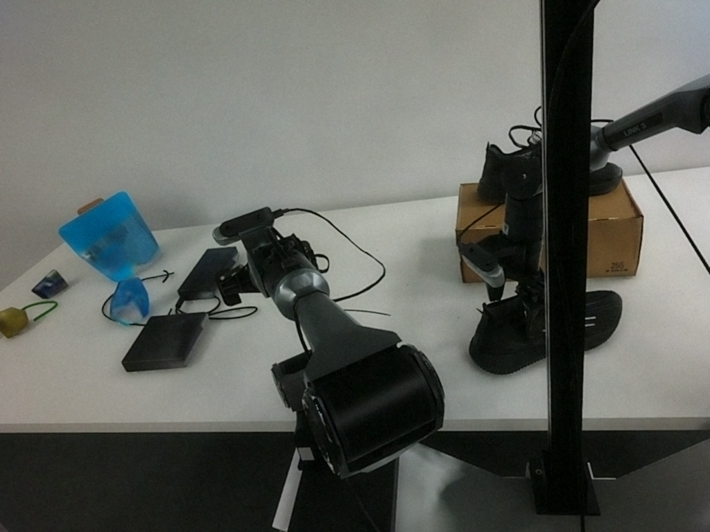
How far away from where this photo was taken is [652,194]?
1165 mm

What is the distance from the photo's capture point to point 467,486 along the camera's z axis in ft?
2.095

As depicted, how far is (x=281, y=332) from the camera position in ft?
3.230

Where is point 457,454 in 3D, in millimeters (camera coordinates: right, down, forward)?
(317, 584, 1545)

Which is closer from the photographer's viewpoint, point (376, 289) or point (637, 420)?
point (637, 420)

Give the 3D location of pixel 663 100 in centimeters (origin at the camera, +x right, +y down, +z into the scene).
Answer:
(31.8, -17.0, 51.3)

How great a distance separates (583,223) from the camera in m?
0.394

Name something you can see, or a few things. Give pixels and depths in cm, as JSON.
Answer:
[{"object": "blue bag", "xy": [99, 233], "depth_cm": 126.3}, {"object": "dark blue packet", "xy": [53, 282], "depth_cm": 133.0}, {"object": "small blue block", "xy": [132, 298], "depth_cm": 112.0}, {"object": "laptop charger", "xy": [227, 258], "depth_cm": 125.2}]

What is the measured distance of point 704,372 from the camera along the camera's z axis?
701 mm

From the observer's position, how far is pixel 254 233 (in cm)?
68.1

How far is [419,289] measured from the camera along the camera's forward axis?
3.345 feet

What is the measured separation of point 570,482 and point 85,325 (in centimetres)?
107.0

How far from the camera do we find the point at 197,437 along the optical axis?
1.824m

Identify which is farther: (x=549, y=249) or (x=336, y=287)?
(x=336, y=287)

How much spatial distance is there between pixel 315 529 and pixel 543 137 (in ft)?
1.657

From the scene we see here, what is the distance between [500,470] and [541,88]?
135.4cm

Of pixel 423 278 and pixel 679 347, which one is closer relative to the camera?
pixel 679 347

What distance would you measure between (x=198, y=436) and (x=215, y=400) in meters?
1.101
